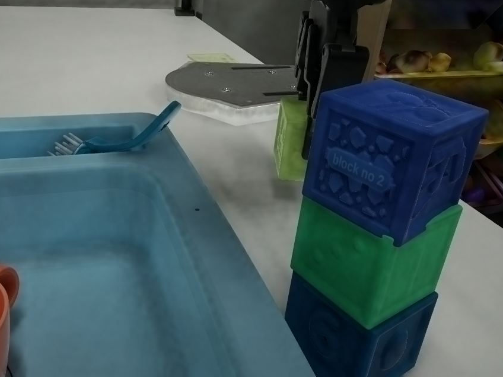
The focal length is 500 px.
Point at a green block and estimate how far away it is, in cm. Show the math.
Position in the image: (354, 261)
Opposite edges: (291, 260), (442, 268)
Span in the image = √((442 − 291)² + (268 − 260)²) = 151 px
Real span ≈ 7.5 cm
Distance from the camera = focal length × real span ÷ span in the image = 500 × 7.5 ÷ 151 = 24.8 cm
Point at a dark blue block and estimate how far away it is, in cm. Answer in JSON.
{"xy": [383, 141], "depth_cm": 20.6}
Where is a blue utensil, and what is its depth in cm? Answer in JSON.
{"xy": [166, 115], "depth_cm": 27.4}
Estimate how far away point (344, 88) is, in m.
0.233
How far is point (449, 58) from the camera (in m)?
1.208
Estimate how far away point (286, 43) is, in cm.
139.0
